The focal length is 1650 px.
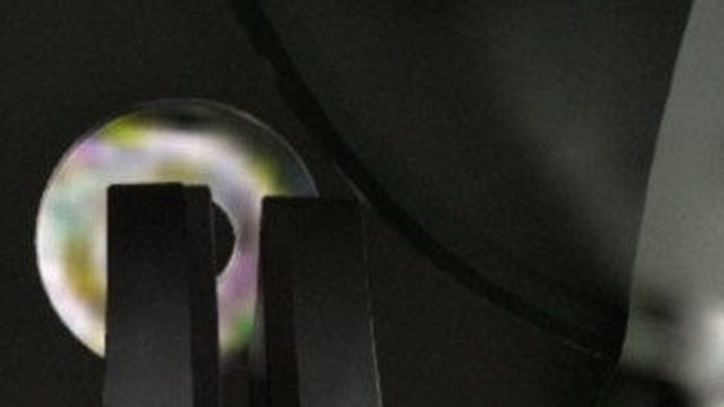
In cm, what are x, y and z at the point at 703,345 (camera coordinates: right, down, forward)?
(2.6, 1.1, 12.9)

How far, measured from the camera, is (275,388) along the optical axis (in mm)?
100

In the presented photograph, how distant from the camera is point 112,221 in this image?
109 millimetres

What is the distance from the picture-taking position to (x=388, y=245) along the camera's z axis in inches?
5.19

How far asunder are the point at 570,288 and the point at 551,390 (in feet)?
0.037

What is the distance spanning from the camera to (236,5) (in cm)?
11.9

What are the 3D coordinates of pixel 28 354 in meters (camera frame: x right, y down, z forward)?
(-0.027, 0.012, 0.132)

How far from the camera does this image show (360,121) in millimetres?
123

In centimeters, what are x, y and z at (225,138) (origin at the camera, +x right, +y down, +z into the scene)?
(-1.0, -0.5, 12.5)

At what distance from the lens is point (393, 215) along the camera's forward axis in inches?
4.93

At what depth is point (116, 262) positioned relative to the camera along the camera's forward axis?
0.350 ft

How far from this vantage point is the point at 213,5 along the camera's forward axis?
0.125 meters

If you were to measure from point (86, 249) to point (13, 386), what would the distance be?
0.58 inches

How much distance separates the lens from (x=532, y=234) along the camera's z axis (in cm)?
13.3
